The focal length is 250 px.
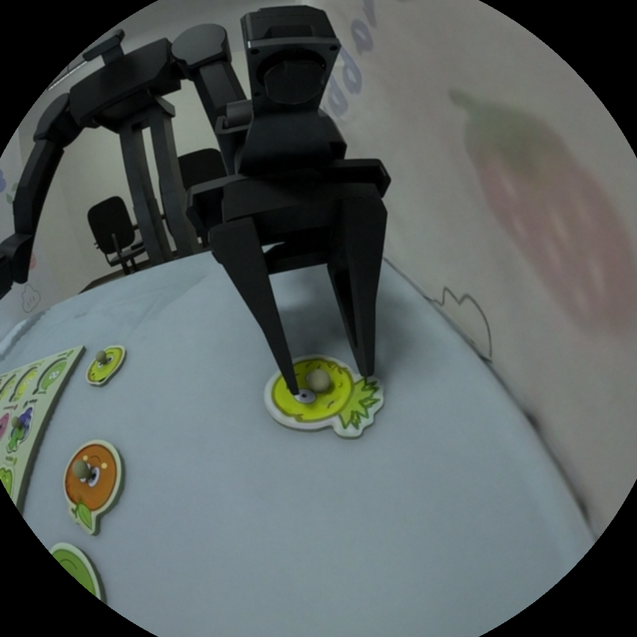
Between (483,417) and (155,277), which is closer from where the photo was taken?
(483,417)

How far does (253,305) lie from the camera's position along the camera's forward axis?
0.095 m

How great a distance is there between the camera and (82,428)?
105 mm

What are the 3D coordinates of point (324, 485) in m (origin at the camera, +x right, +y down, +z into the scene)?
(0.002, 0.070, 0.087)

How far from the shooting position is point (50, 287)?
50.1cm

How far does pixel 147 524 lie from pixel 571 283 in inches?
7.92

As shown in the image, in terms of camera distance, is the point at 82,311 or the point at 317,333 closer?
the point at 317,333

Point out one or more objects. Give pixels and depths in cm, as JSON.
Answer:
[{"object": "wooden fruit puzzle board", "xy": [51, 380], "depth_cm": 14.0}]

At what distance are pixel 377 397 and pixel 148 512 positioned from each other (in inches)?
5.17

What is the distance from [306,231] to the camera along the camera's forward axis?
0.505ft

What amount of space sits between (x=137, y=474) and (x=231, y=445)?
2.37 inches

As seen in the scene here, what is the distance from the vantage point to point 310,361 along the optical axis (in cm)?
14.6

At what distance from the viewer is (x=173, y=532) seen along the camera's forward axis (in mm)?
65

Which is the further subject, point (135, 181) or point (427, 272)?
point (135, 181)

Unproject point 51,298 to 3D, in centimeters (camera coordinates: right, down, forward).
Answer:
(-96.4, -7.1, 50.4)

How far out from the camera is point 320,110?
12.3 centimetres

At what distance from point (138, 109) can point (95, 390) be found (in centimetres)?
67.1

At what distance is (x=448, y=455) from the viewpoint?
0.290 ft
